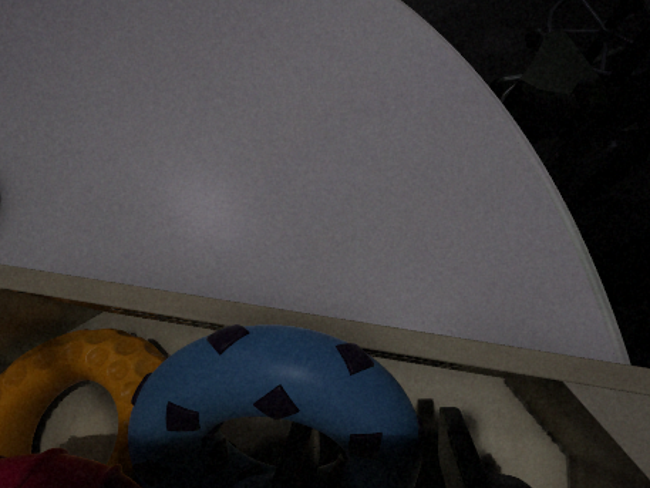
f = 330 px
Give me the direct distance from the surface at column 123, row 34 to the high stool at column 605, row 36. Give it in cm. Answer in JSON.
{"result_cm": 166}

Give me the direct distance from the surface at column 16, row 418 to the surface at column 406, row 234. Give it in cm. Answer in JSON.
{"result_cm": 19}

Give me the direct distance from the surface at column 50, row 251 to the surface at column 340, row 253. Give it in cm. Answer in JSON.
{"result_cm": 16}

Give me the direct distance from the surface at column 168, row 185 to the surface at column 616, row 113. Give it in cm. Answer in JSON.
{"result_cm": 34}

Which is closer to the camera if you compare the high stool at column 605, row 36 and the surface at column 16, row 418? Answer in JSON.
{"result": "surface at column 16, row 418"}

Which is farther from the spot the photo was taken from, the surface at column 616, row 113 or the surface at column 50, row 251? Answer in JSON.
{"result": "surface at column 616, row 113"}

Give me the range from the camera to the surface at column 168, row 185. Give it in cm. Answer in JSON.
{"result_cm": 21}

